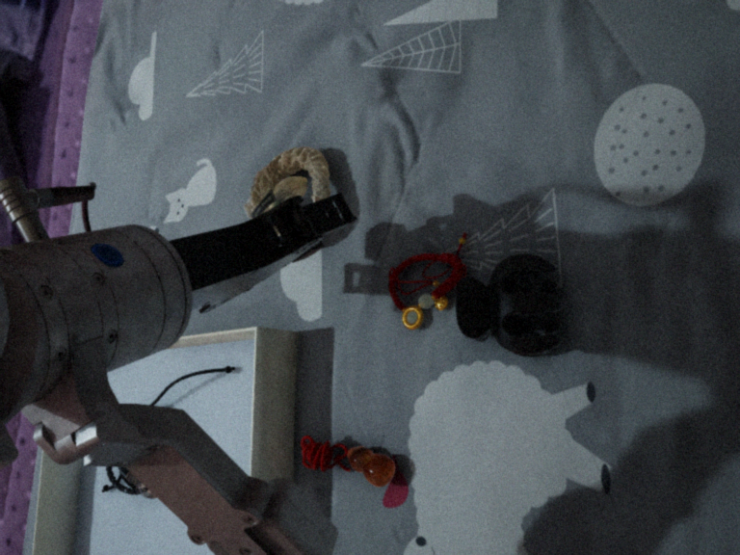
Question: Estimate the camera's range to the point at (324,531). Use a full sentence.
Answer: Along the camera's viewing axis, the point at (324,531) is 31.1 cm out.

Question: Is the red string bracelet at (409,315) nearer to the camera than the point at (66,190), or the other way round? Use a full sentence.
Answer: When the point at (66,190) and the red string bracelet at (409,315) are compared by distance to the camera, the closer is the point at (66,190).

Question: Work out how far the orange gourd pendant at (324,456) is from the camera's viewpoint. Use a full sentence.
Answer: From the lens, the orange gourd pendant at (324,456) is about 42.1 cm away.

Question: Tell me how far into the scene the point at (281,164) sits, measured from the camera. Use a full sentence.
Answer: The camera is separated from the point at (281,164) by 48.2 cm.

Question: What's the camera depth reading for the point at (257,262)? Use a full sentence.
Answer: The point at (257,262) sits 35.3 cm from the camera.

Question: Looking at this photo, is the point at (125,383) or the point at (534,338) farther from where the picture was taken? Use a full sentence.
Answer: When the point at (125,383) and the point at (534,338) are compared by camera distance, the farther is the point at (125,383).

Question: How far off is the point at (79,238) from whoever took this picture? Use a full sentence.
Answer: The point at (79,238) sits 27.5 cm from the camera.

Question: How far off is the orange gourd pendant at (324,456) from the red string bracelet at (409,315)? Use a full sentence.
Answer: A string stretched from the red string bracelet at (409,315) to the orange gourd pendant at (324,456) would measure 9.7 cm.

